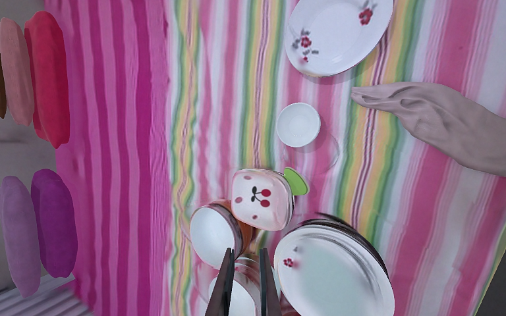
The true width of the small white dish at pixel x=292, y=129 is 7.7 centimetres.
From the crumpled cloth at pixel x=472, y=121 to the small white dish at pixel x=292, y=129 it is 22.6 centimetres.
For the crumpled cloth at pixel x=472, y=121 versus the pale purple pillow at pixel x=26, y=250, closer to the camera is the crumpled cloth.
